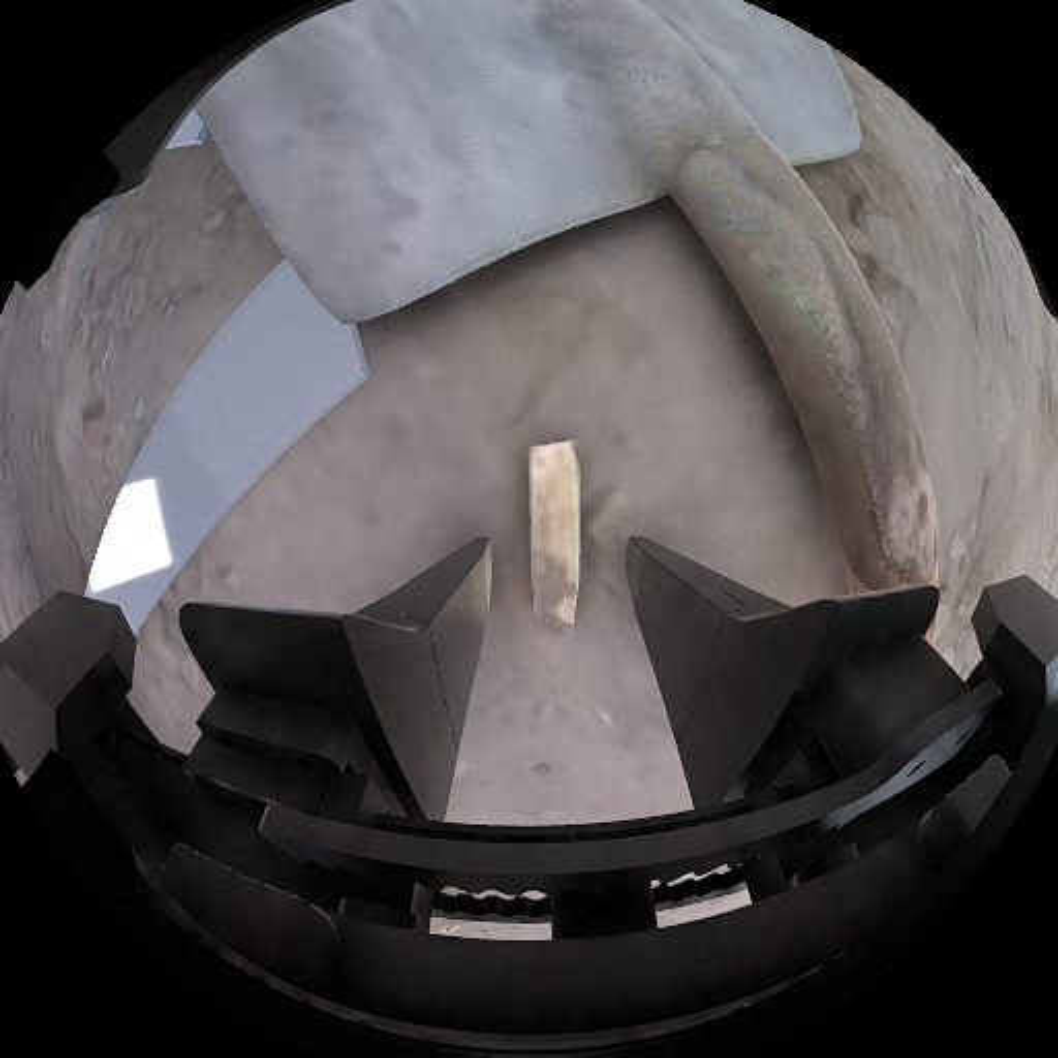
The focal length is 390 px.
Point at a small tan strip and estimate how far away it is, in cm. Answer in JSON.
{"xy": [552, 459], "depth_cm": 10.2}
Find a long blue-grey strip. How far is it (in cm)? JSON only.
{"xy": [236, 391], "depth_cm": 9.3}
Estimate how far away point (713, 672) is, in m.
0.061
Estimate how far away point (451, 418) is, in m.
0.103
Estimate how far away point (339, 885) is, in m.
0.027
